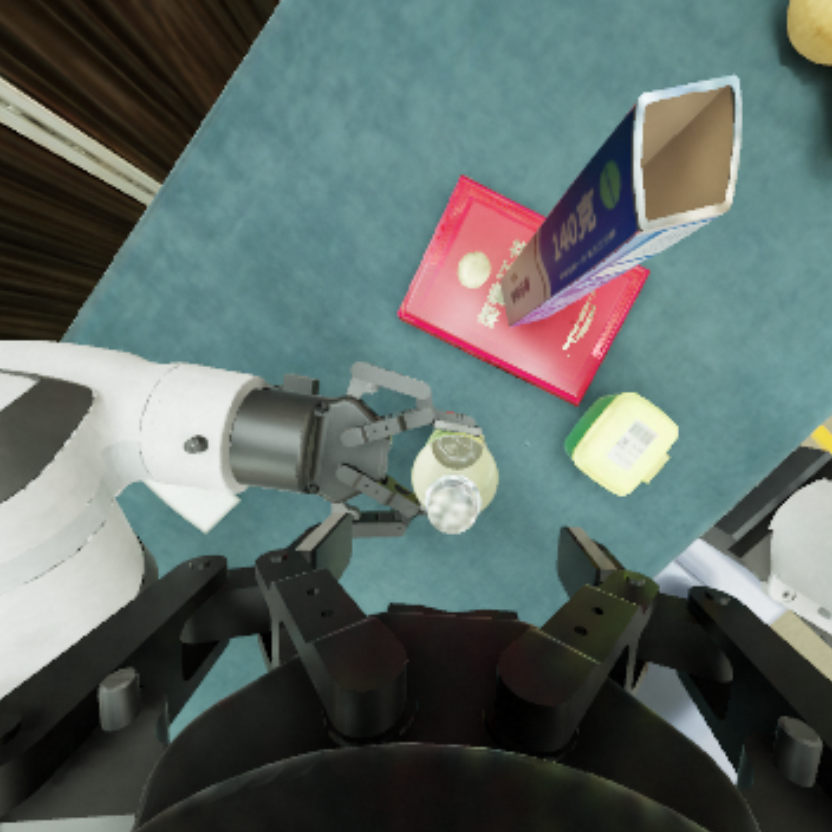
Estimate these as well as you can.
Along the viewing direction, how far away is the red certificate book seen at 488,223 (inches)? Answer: Roughly 14.1 in from the viewpoint.
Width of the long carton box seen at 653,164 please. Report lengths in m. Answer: Looks like 0.059 m.
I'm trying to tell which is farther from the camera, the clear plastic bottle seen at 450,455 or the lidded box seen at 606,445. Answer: That would be the lidded box.
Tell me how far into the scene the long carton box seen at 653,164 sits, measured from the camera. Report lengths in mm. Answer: The camera is 190 mm from the long carton box seen at 653,164.
